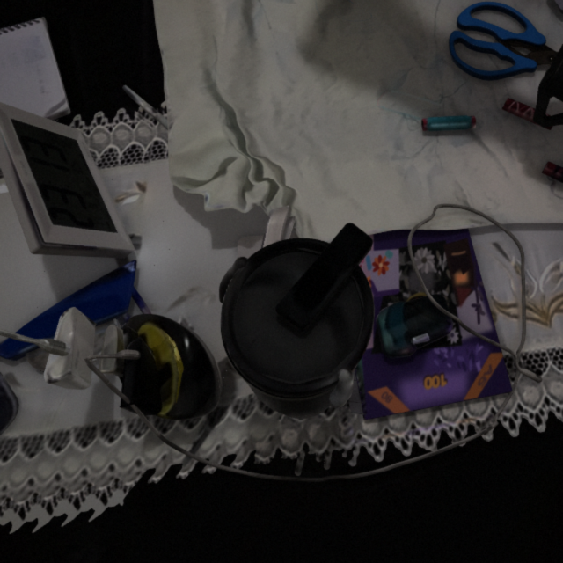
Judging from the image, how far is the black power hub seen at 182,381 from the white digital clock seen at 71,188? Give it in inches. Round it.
approx. 9 inches
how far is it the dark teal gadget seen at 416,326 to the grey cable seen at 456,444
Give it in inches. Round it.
approx. 5 inches
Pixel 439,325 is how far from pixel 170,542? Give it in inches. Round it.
approx. 13 inches
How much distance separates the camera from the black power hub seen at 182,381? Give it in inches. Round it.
approx. 20 inches
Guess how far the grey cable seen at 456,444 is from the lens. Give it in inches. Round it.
approx. 21 inches
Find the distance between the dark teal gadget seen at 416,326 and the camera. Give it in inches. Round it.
approx. 21 inches
